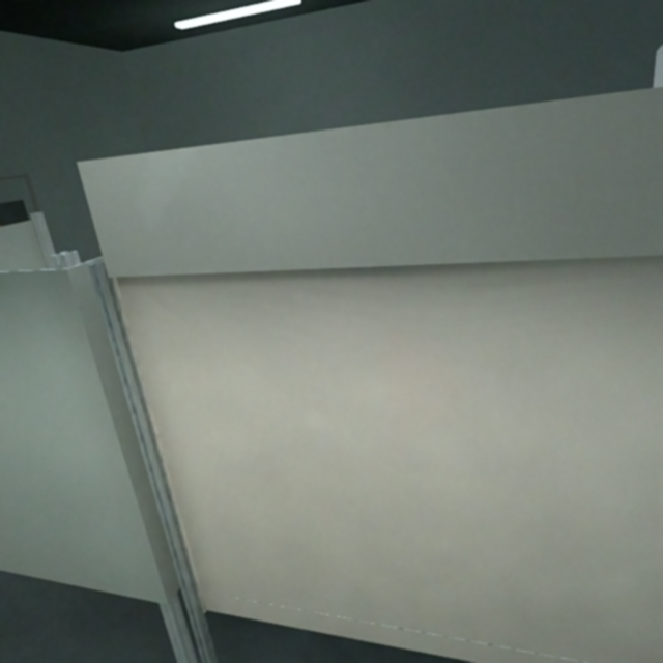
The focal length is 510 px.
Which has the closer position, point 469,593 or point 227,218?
point 227,218

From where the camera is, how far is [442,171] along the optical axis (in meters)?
0.823

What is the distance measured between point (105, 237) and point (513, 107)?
80.7cm

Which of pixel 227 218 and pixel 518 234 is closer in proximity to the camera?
pixel 518 234

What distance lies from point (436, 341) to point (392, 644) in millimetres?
830

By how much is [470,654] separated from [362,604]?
27.4 centimetres

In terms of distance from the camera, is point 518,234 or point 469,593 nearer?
point 518,234

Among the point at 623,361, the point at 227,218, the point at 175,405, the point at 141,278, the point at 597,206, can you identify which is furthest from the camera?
the point at 175,405

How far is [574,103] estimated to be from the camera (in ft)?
2.419

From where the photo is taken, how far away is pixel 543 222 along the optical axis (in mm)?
808

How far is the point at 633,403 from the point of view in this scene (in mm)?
881

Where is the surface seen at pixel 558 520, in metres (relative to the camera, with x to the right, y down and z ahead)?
(0.446, 0.371, 1.009)

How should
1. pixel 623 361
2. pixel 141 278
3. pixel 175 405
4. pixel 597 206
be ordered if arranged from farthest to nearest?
pixel 175 405 > pixel 141 278 > pixel 623 361 > pixel 597 206

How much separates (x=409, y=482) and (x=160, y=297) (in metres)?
0.656

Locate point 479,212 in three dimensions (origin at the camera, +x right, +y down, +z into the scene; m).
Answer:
(0.238, -0.191, 0.830)

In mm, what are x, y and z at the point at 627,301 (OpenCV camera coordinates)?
(474, -47, 824)

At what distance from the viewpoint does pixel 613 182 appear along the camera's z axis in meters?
0.760

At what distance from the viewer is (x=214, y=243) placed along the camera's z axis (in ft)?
3.254

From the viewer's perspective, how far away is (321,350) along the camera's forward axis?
1024 mm

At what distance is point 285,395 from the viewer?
3.580 feet

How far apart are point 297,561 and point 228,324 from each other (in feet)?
2.061

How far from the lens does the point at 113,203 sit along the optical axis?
1025 mm

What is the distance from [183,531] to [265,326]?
2.164ft
